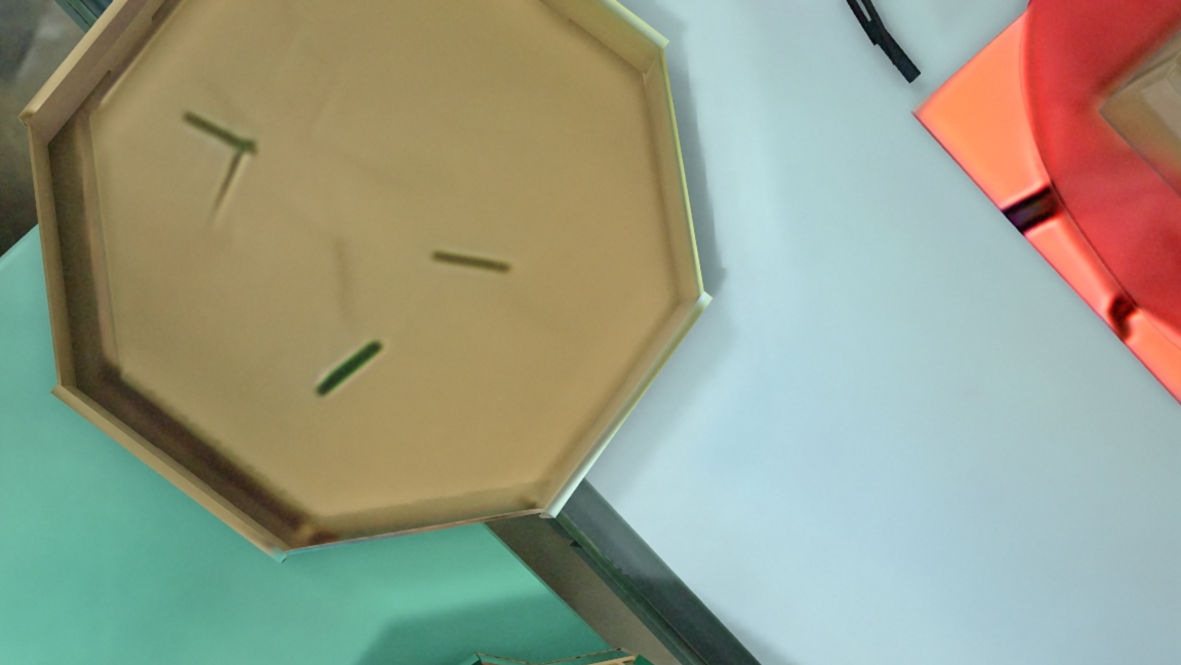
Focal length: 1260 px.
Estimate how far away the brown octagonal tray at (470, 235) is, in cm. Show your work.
Physical size ≈ 32.1 cm
Edge pixels: (47, 299), (692, 222)
Size in the image = sqrt((692 - 47)^2 + (299 - 222)^2) = 650 px
Distance = focal length * physical size / size in the image = 1260 * 32.1 / 650 = 62.2 cm
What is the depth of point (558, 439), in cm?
63.3
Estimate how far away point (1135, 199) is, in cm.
67.7
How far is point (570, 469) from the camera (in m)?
0.607
